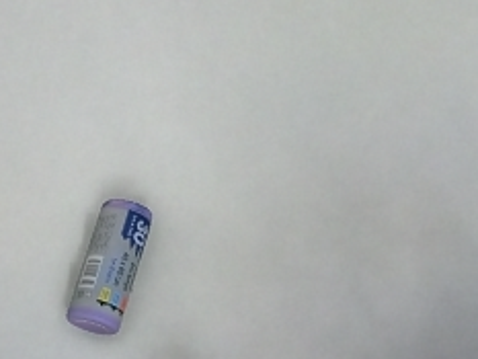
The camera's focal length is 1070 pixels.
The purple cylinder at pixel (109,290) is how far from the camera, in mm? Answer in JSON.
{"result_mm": 898}
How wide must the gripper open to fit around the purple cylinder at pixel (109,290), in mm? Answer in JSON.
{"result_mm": 47}
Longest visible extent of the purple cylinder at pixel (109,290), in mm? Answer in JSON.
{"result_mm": 117}
